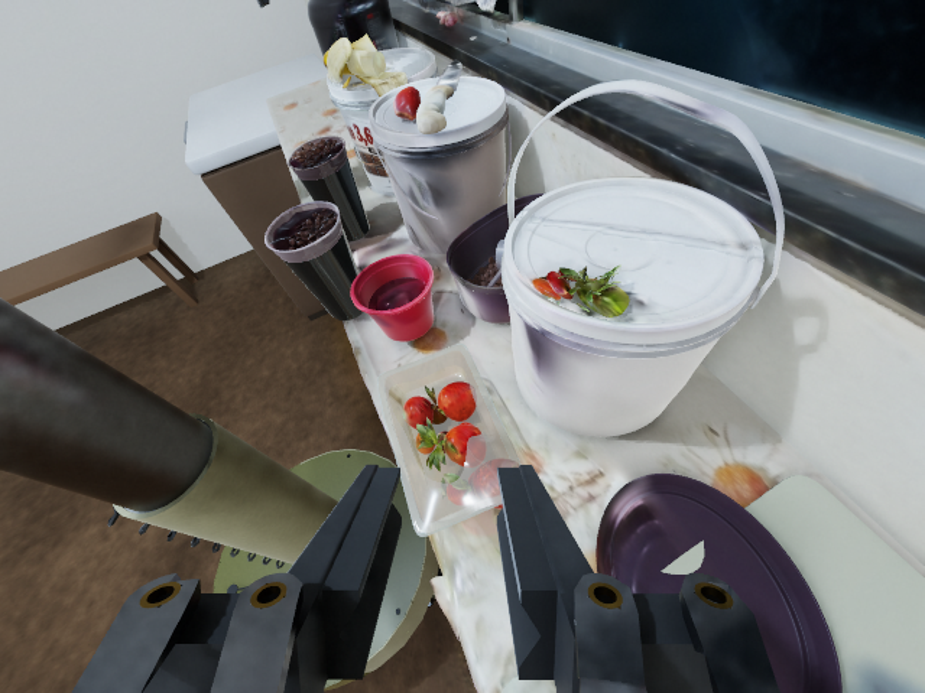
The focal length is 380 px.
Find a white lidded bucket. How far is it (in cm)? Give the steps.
Position in the image: (438, 215)
Edges: (394, 193), (508, 172)
Apparent size = √((508 − 394)² + (193 − 172)²) = 116 px
Real size ≈ 17.1 cm
Depth = focal length × real size / apparent size = 380 × 17.1 / 116 = 56.0 cm
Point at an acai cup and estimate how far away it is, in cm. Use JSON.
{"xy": [323, 253], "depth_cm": 44.1}
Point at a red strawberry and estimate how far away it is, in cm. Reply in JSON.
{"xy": [411, 100], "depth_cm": 48.2}
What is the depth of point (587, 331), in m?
0.250
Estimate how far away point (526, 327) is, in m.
0.299
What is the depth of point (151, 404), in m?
0.482
